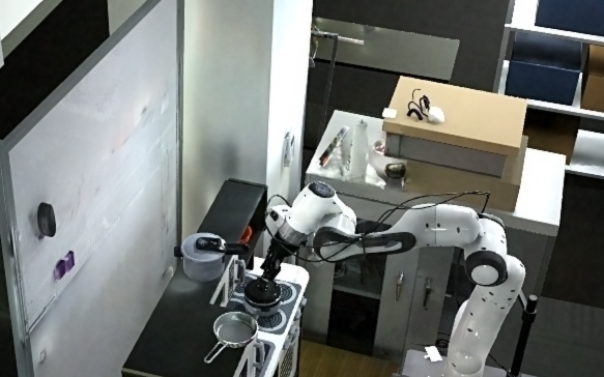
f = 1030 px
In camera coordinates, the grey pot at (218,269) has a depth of 2.97m.
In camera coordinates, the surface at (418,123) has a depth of 3.53m.
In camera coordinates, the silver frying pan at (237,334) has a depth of 2.82m.
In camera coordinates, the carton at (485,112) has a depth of 3.62m.
